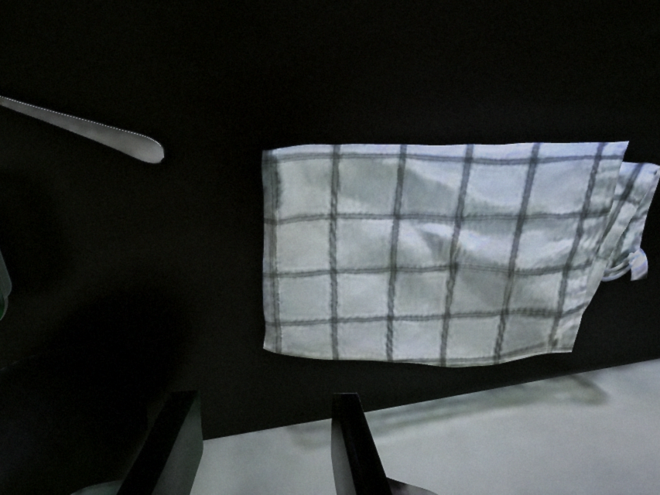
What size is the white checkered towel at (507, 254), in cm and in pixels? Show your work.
Real span ≈ 24.6 cm
Edge pixels: (263, 256), (644, 253)
Span in pixels = √((644 - 263)² + (256 - 253)²) = 381 px
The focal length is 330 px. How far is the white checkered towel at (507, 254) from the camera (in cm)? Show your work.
Distance from the camera = focal length · real span / span in pixels = 330 · 24.6 / 381 = 21.3 cm
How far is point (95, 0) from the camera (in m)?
0.17
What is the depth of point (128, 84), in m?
0.18
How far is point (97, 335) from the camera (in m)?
0.23
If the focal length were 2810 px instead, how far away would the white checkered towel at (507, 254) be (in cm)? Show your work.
Distance from the camera = focal length · real span / span in pixels = 2810 · 24.6 / 381 = 181.4 cm
